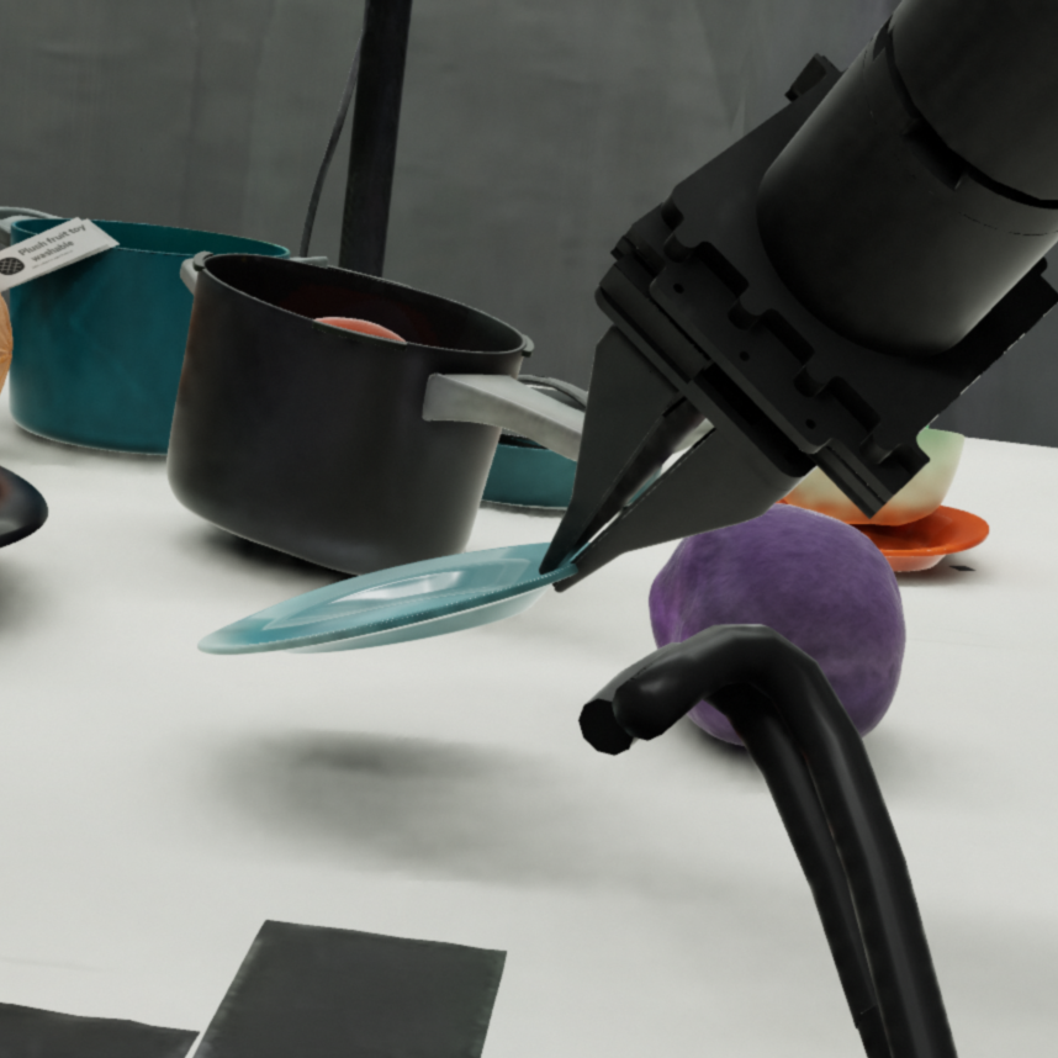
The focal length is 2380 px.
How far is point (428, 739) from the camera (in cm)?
62.8
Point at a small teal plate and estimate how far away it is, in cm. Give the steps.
Location: (339, 622)
Opposite edges: (197, 645), (578, 568)
Apparent span = √((578 − 197)² + (645 − 568)²) = 389 px
Actual span ≈ 9.6 cm
Distance from the camera = focal length × actual span / apparent span = 2380 × 9.6 / 389 = 58.7 cm
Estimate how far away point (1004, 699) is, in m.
0.739
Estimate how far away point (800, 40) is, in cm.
170.1
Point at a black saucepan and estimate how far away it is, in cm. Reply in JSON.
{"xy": [410, 432], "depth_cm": 77.0}
